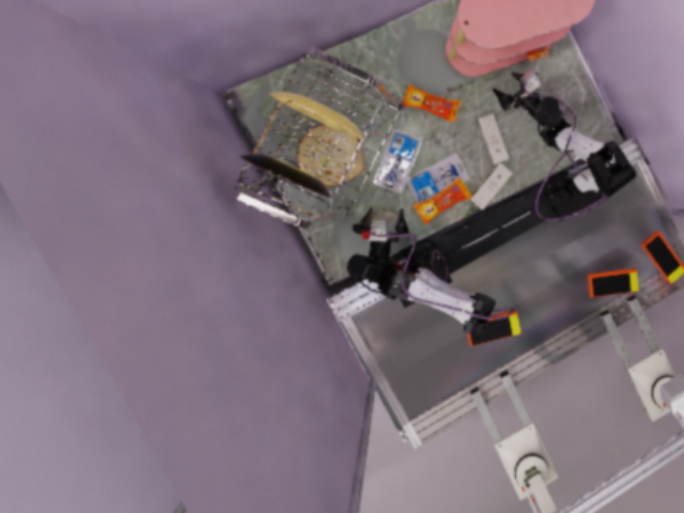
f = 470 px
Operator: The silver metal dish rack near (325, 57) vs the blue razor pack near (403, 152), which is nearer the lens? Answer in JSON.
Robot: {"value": "silver metal dish rack"}
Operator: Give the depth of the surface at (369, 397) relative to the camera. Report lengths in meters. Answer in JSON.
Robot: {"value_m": 1.55}
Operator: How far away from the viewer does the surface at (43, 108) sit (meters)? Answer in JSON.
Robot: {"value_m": 0.77}
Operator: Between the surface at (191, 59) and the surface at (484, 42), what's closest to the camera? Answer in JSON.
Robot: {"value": "surface at (484, 42)"}
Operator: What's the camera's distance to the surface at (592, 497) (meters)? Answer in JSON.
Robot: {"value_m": 0.67}
